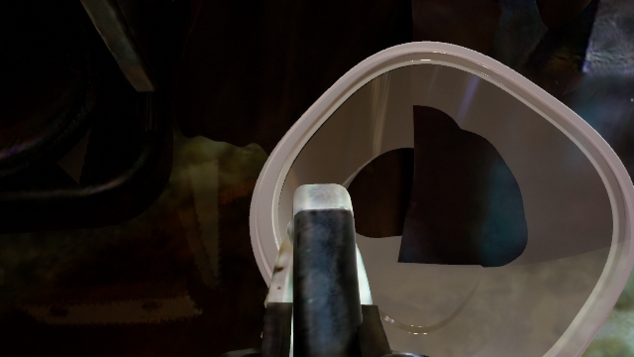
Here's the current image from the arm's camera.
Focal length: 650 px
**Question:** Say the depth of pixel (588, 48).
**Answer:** About 14.2 inches.

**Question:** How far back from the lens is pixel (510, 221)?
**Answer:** 14.1 inches.

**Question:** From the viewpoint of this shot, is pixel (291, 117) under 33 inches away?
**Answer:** yes

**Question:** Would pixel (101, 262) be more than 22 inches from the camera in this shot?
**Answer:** no

